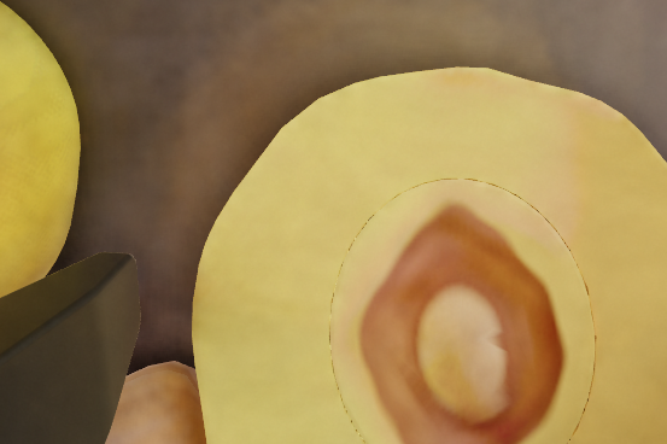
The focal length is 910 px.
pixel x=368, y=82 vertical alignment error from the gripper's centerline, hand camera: Up 2.5cm
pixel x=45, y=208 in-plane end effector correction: Left 5.6cm, up 0.6cm
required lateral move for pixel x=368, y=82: Left
